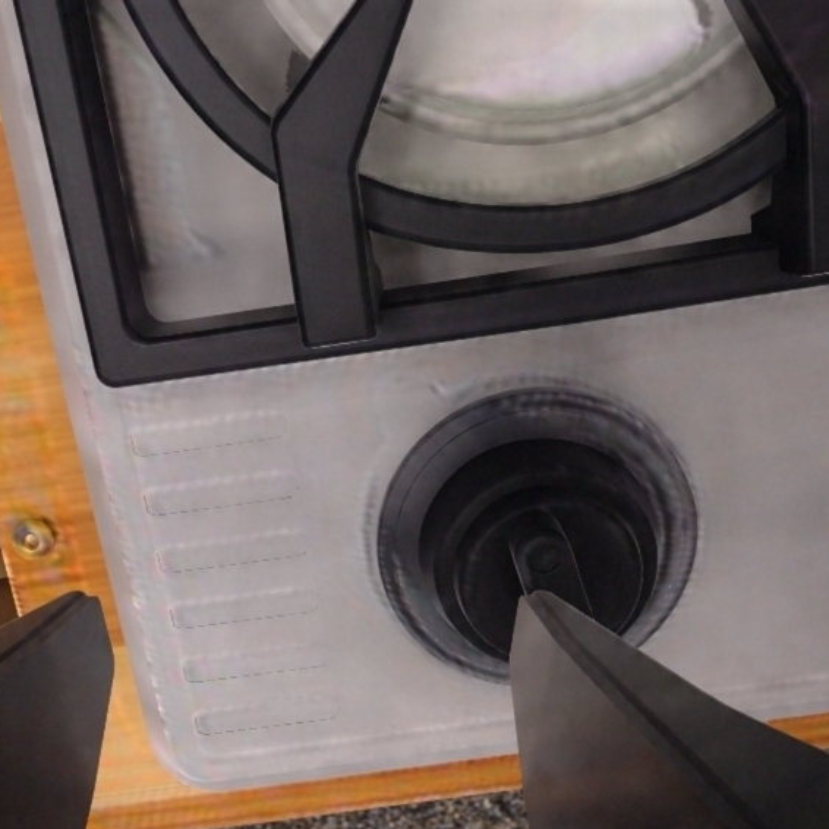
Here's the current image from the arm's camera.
Where does point (37,91) sit laterally compared with the fingertips? In centimeters, please.

left by 3.7

Work out how far the gripper fingertips are from point (205,50). In centimeters, please. Number only.

7.6

tcp to point (113,78) along the approach axis, how far
In centimeters, please. Number only.

8.2

What depth does the camera see point (37,91) at? In centimeters, please. Number only.

15.1

